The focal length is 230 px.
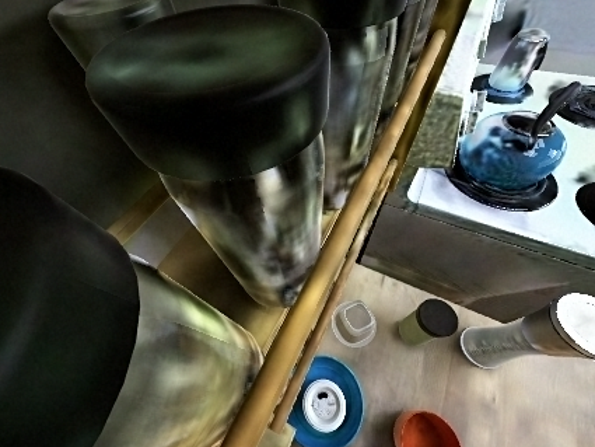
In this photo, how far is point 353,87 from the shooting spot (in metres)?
0.087

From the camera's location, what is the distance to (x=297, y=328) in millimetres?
74

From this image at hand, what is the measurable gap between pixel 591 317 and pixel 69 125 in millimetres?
420

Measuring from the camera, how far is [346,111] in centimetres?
9.4

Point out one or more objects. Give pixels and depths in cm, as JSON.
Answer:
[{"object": "spice jar", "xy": [237, 156], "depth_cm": 3.8}, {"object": "blue kettle", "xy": [494, 143], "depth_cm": 50.8}, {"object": "little tub", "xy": [349, 329], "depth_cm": 35.3}, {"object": "orange cup", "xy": [436, 446], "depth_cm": 31.2}, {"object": "white cylindrical container", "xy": [322, 405], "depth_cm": 26.3}, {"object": "shiny cylindrical container", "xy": [522, 55], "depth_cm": 70.5}]

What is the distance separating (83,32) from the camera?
2.29 inches

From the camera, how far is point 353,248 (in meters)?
0.228

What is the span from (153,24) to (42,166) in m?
0.067

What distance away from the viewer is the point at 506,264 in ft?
1.865

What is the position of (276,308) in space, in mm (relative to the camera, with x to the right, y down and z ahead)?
(-11, 44, 117)

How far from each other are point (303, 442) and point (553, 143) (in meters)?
0.706

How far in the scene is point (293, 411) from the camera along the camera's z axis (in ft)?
1.119

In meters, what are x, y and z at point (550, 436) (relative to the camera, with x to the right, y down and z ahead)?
(0.354, 0.298, 0.311)

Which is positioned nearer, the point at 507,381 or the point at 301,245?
the point at 301,245

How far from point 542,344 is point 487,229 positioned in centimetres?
32.0

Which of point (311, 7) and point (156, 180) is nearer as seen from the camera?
point (311, 7)

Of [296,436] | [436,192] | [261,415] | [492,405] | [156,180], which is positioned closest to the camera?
[261,415]

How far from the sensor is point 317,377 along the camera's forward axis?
1.205ft
